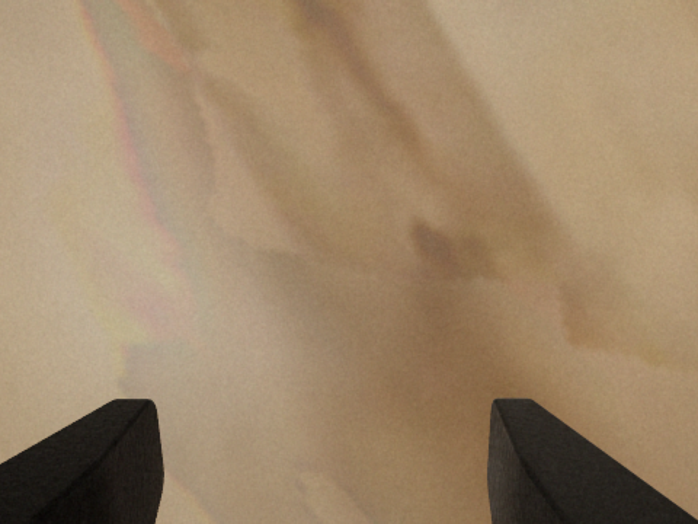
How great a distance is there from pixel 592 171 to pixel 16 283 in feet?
0.369

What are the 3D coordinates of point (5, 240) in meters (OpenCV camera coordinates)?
(-0.068, -0.004, 0.155)

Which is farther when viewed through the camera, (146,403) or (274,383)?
(274,383)

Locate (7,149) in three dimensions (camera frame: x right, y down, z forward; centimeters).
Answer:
(-6.8, -2.3, 15.7)

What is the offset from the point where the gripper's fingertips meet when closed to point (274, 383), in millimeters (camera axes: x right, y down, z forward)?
(-12, 4, 68)

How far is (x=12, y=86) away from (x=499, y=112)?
9.8cm

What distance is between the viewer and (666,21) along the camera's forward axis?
0.464 feet

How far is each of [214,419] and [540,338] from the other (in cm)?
6.2

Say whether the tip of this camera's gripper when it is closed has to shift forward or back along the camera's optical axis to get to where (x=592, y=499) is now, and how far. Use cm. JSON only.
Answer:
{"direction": "back", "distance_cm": 2.4}

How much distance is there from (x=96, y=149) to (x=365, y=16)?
0.059m

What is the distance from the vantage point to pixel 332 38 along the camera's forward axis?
0.493ft

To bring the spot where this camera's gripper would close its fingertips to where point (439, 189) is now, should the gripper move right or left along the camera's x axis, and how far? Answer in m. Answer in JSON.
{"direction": "right", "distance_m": 0.019}

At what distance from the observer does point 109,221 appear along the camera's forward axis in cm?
15.3

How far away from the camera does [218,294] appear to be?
0.485 ft

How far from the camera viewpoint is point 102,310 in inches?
5.93

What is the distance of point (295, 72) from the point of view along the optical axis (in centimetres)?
15.1

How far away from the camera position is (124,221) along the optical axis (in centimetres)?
15.2

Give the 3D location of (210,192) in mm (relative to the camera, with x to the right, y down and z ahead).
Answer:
(-27, -13, 150)

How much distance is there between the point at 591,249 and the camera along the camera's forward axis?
0.455 ft

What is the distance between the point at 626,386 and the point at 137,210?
0.097m

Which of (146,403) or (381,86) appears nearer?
(146,403)

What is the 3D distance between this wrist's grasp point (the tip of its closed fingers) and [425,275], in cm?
7.0

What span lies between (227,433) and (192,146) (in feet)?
0.182

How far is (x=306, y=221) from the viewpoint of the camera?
147 millimetres
